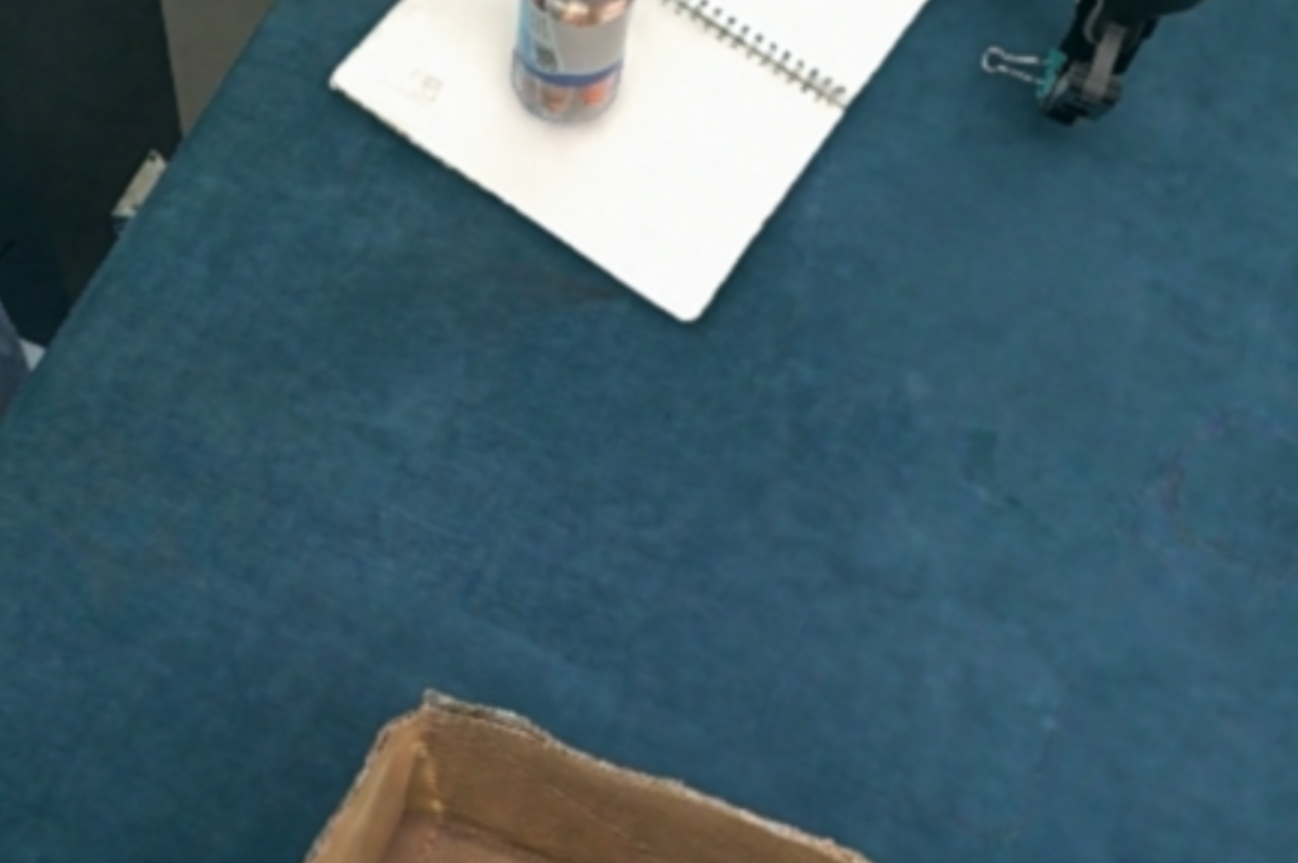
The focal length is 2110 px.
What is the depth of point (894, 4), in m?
1.110
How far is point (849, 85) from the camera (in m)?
1.083
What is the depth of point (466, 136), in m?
1.017
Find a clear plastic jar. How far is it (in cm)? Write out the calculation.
Pixel: (586, 79)
Edge pixels: (515, 38), (623, 59)
Apparent size = sqrt((623 - 515)**2 + (59 - 38)**2) = 110 px
Real size ~ 5.1 cm
Distance from the camera = focal length * real size / apparent size = 2110 * 5.1 / 110 = 97.8 cm
